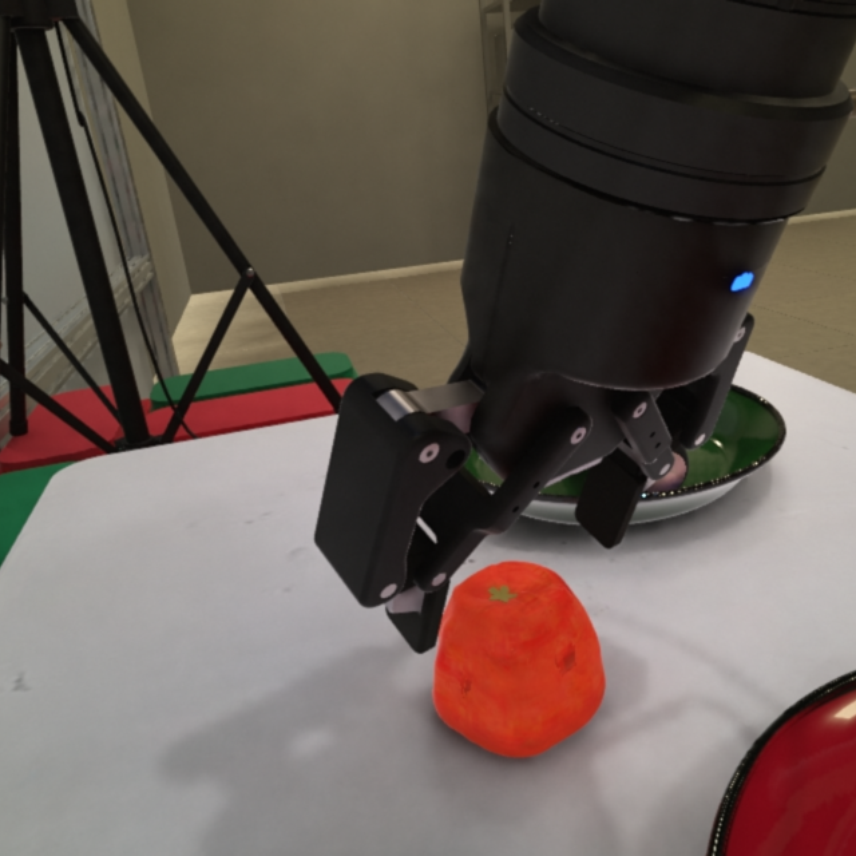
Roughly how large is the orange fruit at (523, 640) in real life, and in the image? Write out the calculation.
True size: about 7.0 cm
Opposite edges: (512, 756), (531, 563)
Apparent size = sqrt((531 - 512)^2 + (756 - 563)^2) = 194 px
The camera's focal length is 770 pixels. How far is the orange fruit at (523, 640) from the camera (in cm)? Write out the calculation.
Distance = focal length * true size / apparent size = 770 * 7.0 / 194 = 27.8 cm
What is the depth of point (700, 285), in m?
0.166
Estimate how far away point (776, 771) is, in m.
0.231
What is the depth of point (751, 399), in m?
0.516
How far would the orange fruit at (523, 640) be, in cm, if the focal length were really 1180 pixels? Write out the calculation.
Distance = focal length * true size / apparent size = 1180 * 7.0 / 194 = 42.6 cm
